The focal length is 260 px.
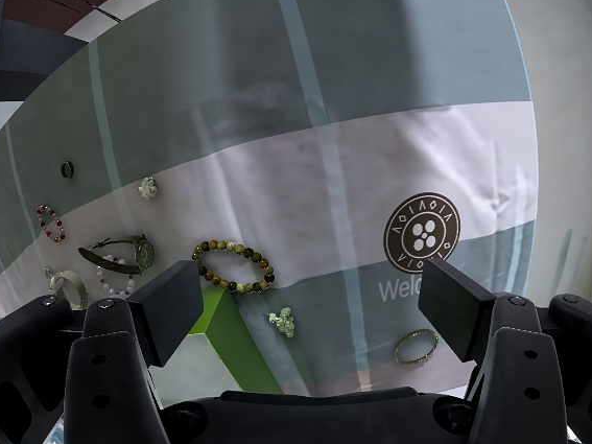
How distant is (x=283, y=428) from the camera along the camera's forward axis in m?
0.03

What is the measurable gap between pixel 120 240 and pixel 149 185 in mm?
64

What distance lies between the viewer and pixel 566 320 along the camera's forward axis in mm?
35

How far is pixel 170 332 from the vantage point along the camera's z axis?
0.223 feet

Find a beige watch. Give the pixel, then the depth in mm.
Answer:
(77, 281), 249 mm

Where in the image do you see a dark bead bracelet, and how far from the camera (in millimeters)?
[252,254], 230 millimeters

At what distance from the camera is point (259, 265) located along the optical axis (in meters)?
0.23

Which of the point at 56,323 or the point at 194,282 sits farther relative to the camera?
the point at 194,282

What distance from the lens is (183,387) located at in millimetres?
310

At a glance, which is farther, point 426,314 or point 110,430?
point 426,314

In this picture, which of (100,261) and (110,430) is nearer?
(110,430)

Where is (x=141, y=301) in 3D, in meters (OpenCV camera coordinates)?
(-0.040, 0.020, 0.057)

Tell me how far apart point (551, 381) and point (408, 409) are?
2.0 cm

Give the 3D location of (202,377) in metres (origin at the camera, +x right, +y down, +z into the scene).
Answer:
(-0.130, 0.212, 0.298)

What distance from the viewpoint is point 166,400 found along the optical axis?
32.6 cm

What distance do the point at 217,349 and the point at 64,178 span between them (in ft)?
0.82

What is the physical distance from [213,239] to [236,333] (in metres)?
0.09

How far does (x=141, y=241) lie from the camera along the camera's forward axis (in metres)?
0.22

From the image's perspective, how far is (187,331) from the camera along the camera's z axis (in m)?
0.08
